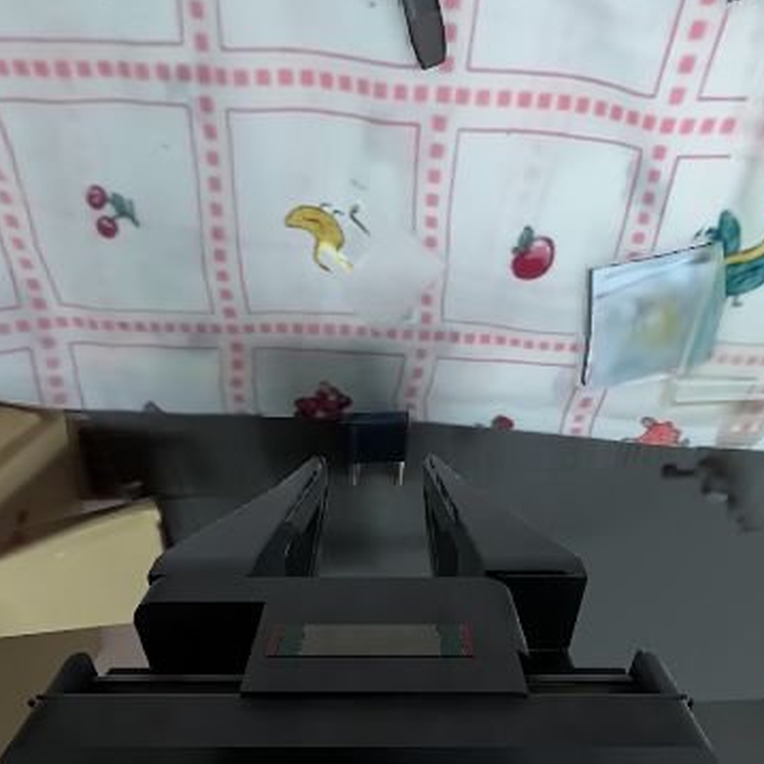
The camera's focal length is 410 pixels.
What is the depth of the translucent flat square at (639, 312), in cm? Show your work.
Actual size ≈ 5.3 cm
Opposite edges: (587, 312), (723, 312)
Size in the image = 723 - 587 = 136 px
Depth = focal length × actual size / size in the image = 410 × 5.3 / 136 = 16.0 cm
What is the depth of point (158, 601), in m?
0.075
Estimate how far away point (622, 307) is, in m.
0.154
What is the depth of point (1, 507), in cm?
15.6
